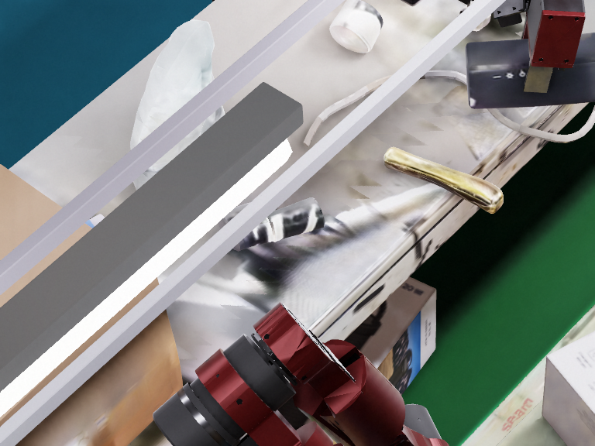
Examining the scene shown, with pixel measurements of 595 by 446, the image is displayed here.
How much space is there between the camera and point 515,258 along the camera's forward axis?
2.846 metres

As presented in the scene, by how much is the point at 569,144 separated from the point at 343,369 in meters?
1.203

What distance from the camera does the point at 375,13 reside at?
95.74 inches

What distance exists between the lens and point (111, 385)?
2031mm

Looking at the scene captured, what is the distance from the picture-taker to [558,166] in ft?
9.664

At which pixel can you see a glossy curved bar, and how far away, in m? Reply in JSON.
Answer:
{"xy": [431, 172], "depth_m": 2.290}

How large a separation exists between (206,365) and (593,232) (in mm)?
1180

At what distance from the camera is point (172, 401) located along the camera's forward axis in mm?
1789

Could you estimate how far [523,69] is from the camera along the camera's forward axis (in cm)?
227.1

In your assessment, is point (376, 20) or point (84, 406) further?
point (376, 20)

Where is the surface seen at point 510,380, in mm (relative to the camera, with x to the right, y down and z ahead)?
(265, 196, 2719)

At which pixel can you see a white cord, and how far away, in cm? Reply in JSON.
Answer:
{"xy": [543, 135], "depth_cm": 235.2}

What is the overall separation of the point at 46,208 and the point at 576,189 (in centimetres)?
105.0

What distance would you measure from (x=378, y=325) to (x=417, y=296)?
65mm

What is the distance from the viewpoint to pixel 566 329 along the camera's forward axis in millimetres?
2767

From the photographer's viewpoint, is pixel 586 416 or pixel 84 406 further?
pixel 586 416

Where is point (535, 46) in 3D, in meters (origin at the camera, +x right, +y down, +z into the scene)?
(0.236, -0.176, 2.167)

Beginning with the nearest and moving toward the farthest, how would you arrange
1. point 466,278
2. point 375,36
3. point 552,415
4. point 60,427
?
1. point 60,427
2. point 375,36
3. point 552,415
4. point 466,278

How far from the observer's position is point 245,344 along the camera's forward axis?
178.2 centimetres
